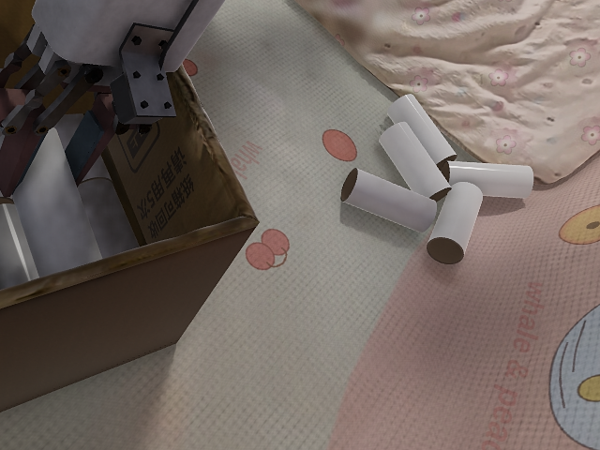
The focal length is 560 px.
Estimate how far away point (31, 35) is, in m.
0.293
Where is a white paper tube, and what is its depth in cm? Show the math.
Pixel: (462, 217)
Endpoints: (438, 216), (472, 229)
Span in pixels = √((472 - 438)² + (229 - 216)²) = 36 px
True span ≈ 3.9 cm
Distance from the camera = focal length × true span / span in pixels = 560 × 3.9 / 36 = 60.7 cm
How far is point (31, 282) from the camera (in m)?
0.267
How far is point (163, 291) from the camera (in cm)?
35.5
